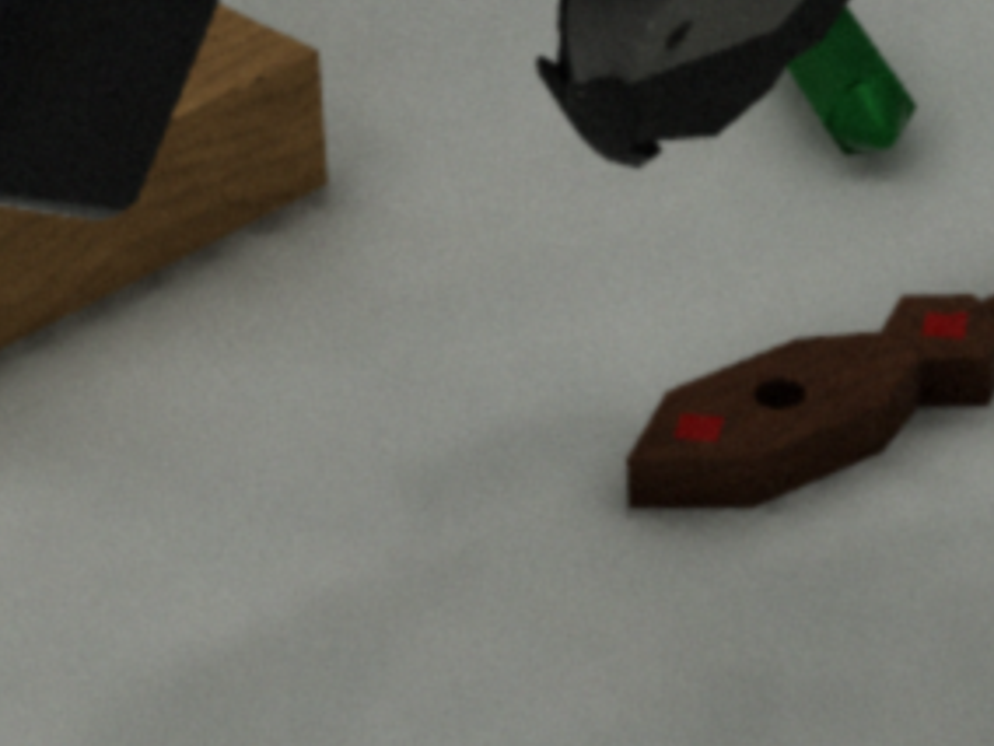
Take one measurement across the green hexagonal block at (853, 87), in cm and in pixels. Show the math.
Actual size: about 1.6 cm
Opposite edges: (816, 114), (888, 63)
Apparent size = sqrt((888 - 816)^2 + (114 - 63)^2) = 88 px
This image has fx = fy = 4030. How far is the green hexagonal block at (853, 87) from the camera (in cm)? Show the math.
Depth = focal length * actual size / apparent size = 4030 * 1.6 / 88 = 73.3 cm
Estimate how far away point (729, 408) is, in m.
0.649
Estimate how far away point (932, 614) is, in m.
0.620
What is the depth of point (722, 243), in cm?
71.2
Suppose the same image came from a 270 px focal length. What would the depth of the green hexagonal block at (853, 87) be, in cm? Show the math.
Depth = focal length * actual size / apparent size = 270 * 1.6 / 88 = 4.9 cm
